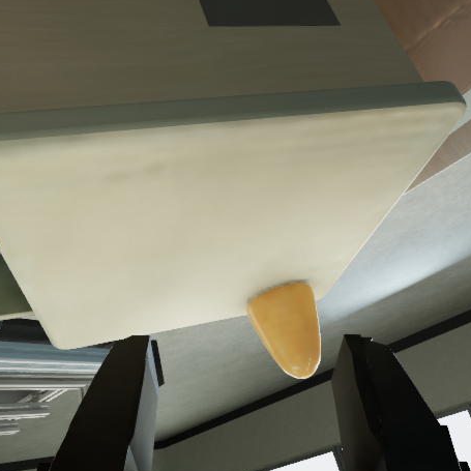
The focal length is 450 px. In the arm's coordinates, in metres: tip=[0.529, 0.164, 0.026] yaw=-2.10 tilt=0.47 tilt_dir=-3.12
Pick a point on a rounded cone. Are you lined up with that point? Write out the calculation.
Rounded cone: pixel (289, 347)
Where the gripper would land: (206, 210)
Gap right in the picture: about 0.031 m
Gap up in the picture: about -0.084 m
Picture right, in the arm's axes = (cos(yaw), sin(yaw)) = (cos(-2.10), sin(-2.10)) = (-0.505, -0.863)
Picture up, in the arm's axes = (-sin(yaw), cos(yaw)) = (0.863, -0.505)
Move = gap right * picture right + gap up * picture up = 0.031 * (-0.505, -0.863) + (-0.084) * (0.863, -0.505) = (-0.088, 0.016) m
Goal = tip + move = (0.529, 0.164) + (-0.088, 0.016) = (0.441, 0.180) m
Length of the move = sqrt((-0.088)^2 + 0.016^2) = 0.089 m
Lined up (within 0.02 m)? 0.089 >= 0.02, so no
